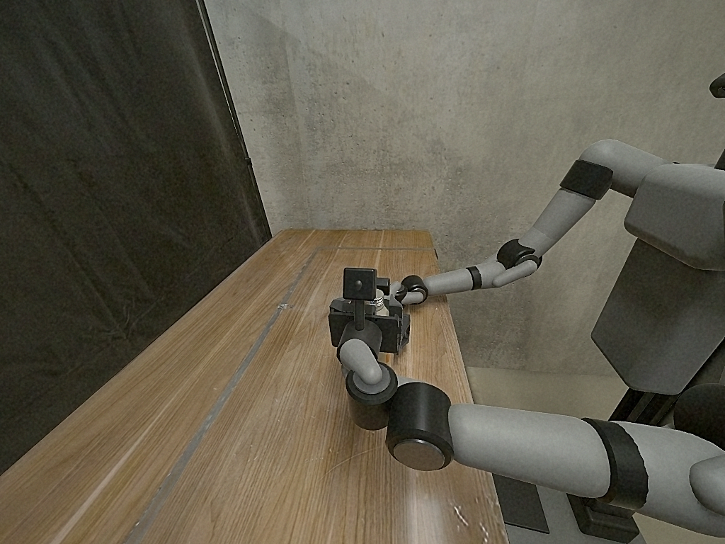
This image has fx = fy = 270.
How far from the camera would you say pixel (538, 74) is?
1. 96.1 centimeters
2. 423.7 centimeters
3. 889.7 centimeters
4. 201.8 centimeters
1. 96.1 centimeters
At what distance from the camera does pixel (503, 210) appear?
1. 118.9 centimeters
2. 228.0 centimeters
1. 118.9 centimeters
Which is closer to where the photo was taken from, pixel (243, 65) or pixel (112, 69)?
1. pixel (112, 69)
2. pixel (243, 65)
1. pixel (112, 69)
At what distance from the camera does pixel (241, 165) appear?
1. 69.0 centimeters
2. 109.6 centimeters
2. 109.6 centimeters
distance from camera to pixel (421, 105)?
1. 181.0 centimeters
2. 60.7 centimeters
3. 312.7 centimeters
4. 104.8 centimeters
4. 104.8 centimeters
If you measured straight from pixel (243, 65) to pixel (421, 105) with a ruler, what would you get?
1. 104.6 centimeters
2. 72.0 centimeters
2. 72.0 centimeters
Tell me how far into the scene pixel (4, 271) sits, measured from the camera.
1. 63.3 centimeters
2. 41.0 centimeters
2. 41.0 centimeters
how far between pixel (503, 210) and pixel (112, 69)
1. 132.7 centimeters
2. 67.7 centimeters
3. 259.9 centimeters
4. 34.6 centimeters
1. 132.7 centimeters
